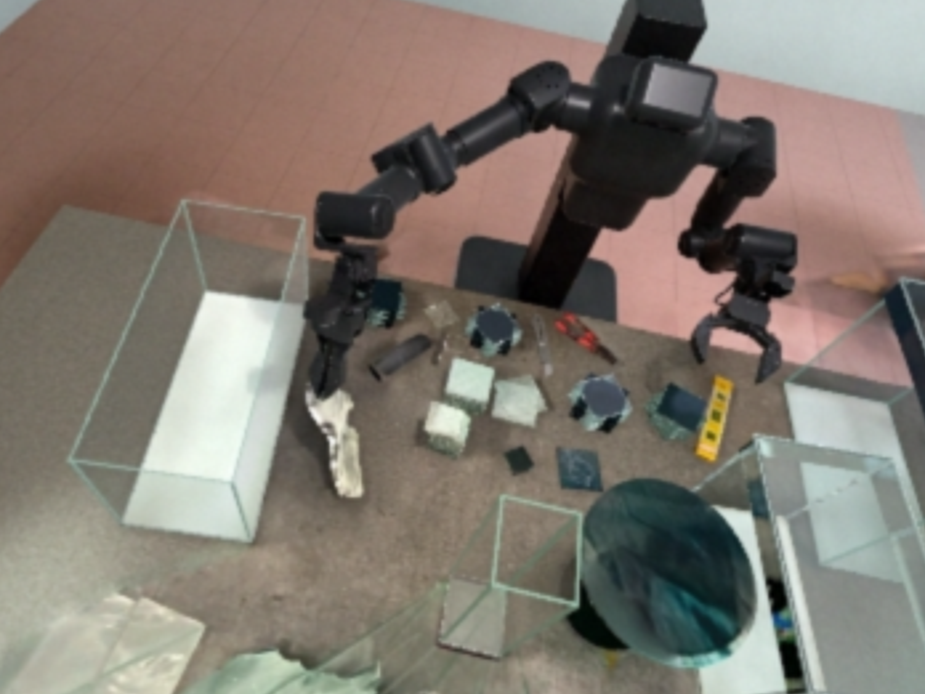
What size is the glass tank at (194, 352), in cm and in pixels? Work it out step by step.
Real size ~ 64.0 cm
Opposite edges: (153, 528), (229, 208)
Size in the image = sqrt((229 - 153)**2 + (528 - 208)**2) = 329 px
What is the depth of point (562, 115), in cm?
131.2
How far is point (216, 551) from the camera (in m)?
1.172
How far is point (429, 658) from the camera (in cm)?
110.3
